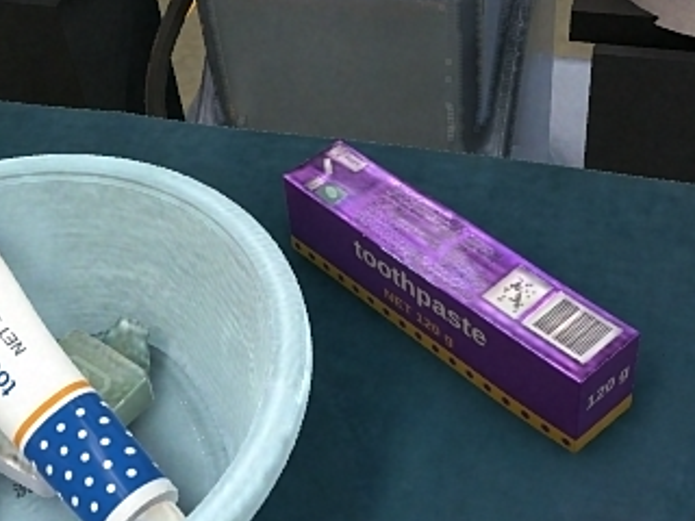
farther from camera (point (192, 172) vs the purple toothpaste box at pixel (474, 318)): point (192, 172)
Euclidean the purple toothpaste box at pixel (474, 318)–point (192, 172): 0.222 m
est. distance point (83, 435) to point (600, 263): 0.269 m
closer: point (27, 352) or point (600, 263): point (27, 352)
less depth (point (1, 70) vs point (683, 428)): point (683, 428)
viewer distance to point (329, 387): 0.560 m
